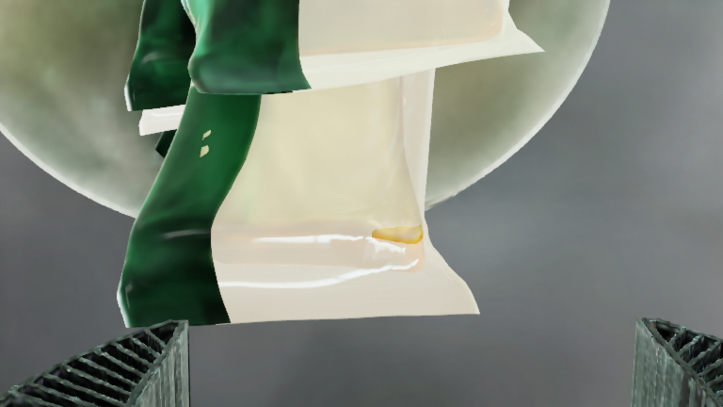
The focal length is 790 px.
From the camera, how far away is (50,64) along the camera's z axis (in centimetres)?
38.1

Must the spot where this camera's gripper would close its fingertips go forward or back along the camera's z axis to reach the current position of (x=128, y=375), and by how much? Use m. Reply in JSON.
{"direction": "back", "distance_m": 0.042}

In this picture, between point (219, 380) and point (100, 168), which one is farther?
point (219, 380)

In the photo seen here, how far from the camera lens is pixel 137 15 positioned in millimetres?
431

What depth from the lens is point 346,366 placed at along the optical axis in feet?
1.343

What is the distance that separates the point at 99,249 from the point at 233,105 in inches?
7.16

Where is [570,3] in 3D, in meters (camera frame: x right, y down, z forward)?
(0.096, -0.092, 0.364)

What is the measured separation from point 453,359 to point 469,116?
0.410 ft

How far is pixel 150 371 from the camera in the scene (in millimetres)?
145

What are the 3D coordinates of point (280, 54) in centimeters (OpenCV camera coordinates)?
(-2.6, -4.8, 25.7)

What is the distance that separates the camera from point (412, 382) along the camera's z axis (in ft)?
1.335

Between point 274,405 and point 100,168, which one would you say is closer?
point 100,168

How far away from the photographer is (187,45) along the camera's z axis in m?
0.335

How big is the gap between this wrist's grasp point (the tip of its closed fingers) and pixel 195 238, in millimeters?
91

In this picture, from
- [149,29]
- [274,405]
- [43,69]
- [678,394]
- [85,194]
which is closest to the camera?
[678,394]

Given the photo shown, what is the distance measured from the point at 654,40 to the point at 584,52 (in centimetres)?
17.6

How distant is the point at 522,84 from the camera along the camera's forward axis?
1.234 feet

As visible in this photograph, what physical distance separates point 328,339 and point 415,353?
0.151ft

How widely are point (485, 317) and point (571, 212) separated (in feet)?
0.255

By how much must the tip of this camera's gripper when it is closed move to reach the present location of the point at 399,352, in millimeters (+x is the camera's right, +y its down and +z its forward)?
(9, 44, 224)

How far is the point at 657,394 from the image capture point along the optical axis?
0.158 meters

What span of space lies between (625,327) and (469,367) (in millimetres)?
86

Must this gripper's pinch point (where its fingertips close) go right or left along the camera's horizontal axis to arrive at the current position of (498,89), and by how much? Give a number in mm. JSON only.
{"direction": "right", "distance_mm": 57}

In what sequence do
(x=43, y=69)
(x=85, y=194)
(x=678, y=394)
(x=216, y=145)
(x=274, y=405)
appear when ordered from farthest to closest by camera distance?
(x=274, y=405) > (x=43, y=69) > (x=85, y=194) > (x=216, y=145) > (x=678, y=394)

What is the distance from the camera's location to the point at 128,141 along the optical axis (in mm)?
389

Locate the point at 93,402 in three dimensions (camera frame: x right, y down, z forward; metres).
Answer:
(-0.046, 0.034, 0.137)

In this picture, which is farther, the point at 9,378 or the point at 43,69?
the point at 9,378
